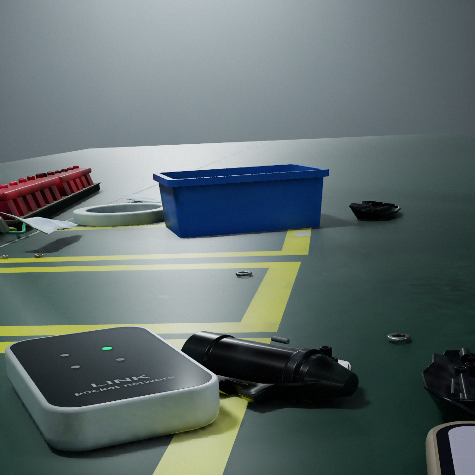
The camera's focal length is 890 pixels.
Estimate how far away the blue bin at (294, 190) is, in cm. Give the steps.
Actual size ≈ 14.3 cm
Opposite edges: (162, 205), (321, 195)
Apparent size = √((321 − 162)² + (205 − 195)²) = 159 px
Depth = focal length × actual size / apparent size = 890 × 14.3 / 159 = 80.0 cm
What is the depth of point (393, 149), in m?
1.981
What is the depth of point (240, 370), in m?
0.332
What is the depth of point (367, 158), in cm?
169.9
